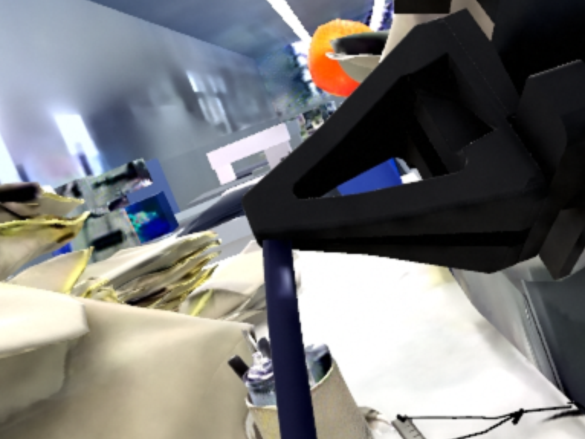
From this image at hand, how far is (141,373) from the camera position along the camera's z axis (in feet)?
2.164

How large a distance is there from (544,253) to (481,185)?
79 millimetres

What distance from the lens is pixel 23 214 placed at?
88.8 cm

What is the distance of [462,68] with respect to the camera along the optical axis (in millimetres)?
194

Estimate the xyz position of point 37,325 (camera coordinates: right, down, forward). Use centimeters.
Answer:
(-22.0, 9.1, 60.2)

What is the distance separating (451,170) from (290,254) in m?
0.052

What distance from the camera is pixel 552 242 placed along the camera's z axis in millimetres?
236

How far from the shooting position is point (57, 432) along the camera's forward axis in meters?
0.611

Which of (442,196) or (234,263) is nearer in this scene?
(442,196)

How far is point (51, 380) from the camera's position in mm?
660

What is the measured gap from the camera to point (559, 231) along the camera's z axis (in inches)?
8.96

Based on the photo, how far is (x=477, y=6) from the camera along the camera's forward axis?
21.22 inches

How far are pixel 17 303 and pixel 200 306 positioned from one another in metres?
0.451

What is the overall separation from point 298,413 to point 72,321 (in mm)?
486

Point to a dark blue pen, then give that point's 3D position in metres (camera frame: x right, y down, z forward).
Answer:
[292,429], at (0.000, 0.051, 0.169)

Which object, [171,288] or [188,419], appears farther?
[171,288]

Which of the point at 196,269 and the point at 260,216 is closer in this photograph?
the point at 260,216

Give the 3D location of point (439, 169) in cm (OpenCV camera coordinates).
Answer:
(4.6, -1.6, 21.9)
